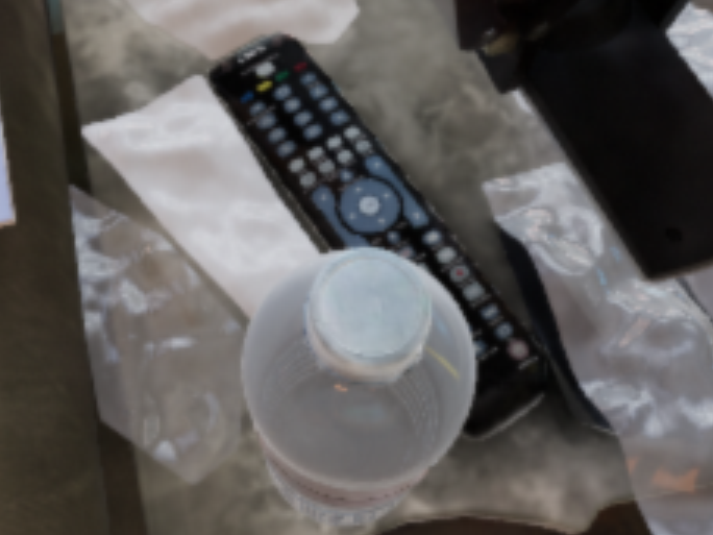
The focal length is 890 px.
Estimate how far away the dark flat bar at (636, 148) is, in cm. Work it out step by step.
True size: about 5.1 cm
Edge pixels: (581, 188), (711, 94)
Size in pixels = sqrt((711 - 581)^2 + (188 - 94)^2) = 160 px
Distance = focal length * true size / size in pixels = 890 * 5.1 / 160 = 28.4 cm
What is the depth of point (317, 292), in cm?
19.3
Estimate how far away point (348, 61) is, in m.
0.45
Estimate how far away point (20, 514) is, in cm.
26.9
